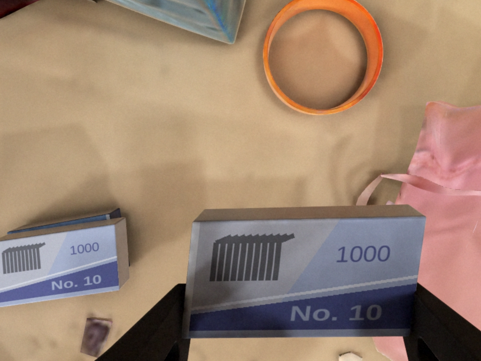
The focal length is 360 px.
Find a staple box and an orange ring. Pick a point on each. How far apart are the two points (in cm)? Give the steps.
Staple box: pixel (313, 278), depth ≈ 9.2 cm
Orange ring: pixel (374, 67), depth ≈ 17.1 cm
Difference across the image ≈ 8.3 cm
Depth difference = 17.1 − 9.2 = 7.9 cm
Distance = √(difference across the image² + depth difference²) = √(8.3² + 7.9²) = 11.5 cm
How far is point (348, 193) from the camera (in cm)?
19.4
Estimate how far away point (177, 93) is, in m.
0.188
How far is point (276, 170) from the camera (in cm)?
19.2
